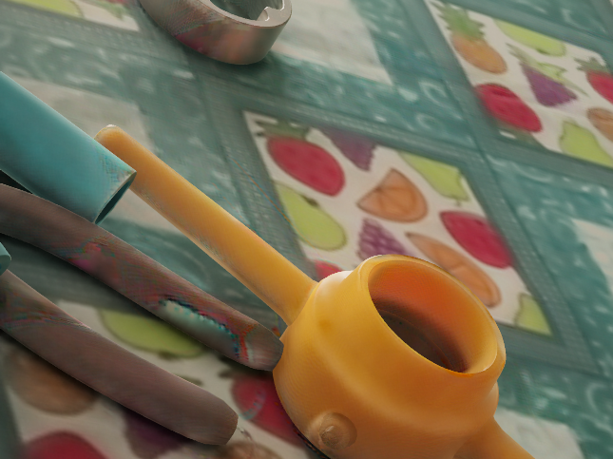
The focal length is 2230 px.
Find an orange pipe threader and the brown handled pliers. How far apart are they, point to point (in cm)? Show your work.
Orange pipe threader: pixel (384, 341), depth: about 57.1 cm
Brown handled pliers: pixel (161, 286), depth: about 58.3 cm
Offset across the image: about 6.0 cm
Depth offset = 58.3 - 57.1 = 1.2 cm
Straight-line distance = sqrt(offset across the image^2 + depth offset^2) = sqrt(6.0^2 + 1.2^2) = 6.1 cm
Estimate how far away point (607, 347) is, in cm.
70.3
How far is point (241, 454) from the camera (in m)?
0.565
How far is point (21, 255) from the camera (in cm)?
57.6
